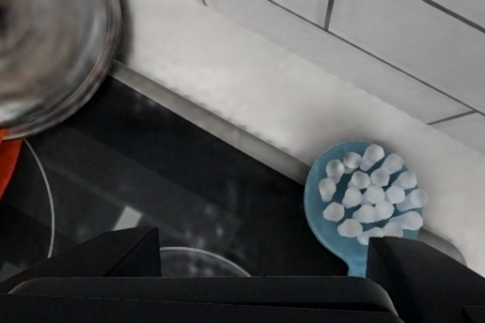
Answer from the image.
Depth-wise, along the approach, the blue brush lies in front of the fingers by 2.2 cm.
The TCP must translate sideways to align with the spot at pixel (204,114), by 2.4 cm left.
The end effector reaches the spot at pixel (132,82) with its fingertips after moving 5.1 cm left, 4.3 cm up and 5.9 cm forward.
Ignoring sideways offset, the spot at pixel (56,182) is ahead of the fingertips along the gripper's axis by 4.9 cm.
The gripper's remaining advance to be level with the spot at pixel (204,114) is 5.5 cm.
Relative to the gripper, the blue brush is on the right.
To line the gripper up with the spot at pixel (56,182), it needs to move 8.1 cm left.
